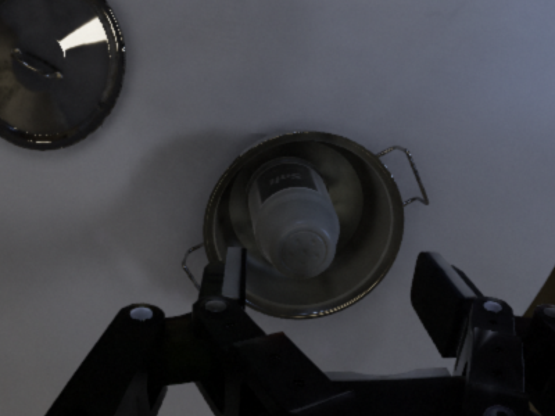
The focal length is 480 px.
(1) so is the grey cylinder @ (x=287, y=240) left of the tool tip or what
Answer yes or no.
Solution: yes
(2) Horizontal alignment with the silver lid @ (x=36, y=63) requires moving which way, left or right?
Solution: left
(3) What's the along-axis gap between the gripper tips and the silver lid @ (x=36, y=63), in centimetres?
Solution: 9.0 centimetres
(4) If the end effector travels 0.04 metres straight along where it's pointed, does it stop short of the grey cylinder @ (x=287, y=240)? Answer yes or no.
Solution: no
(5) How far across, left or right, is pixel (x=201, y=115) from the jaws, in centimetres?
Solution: left: 5.4 centimetres
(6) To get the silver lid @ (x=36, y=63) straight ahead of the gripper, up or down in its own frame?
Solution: up
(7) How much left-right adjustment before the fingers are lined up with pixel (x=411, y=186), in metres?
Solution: right: 0.065 metres
